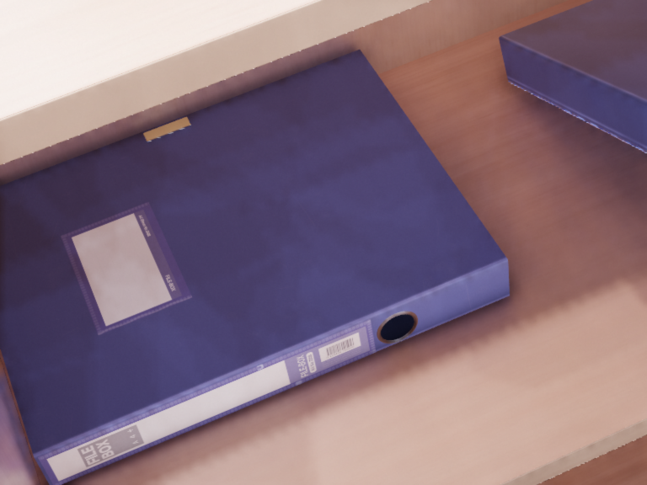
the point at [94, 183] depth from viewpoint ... 0.929m.
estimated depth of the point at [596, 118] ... 0.849m.
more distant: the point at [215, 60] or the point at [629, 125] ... The point at [629, 125].
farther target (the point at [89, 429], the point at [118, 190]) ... The point at [118, 190].
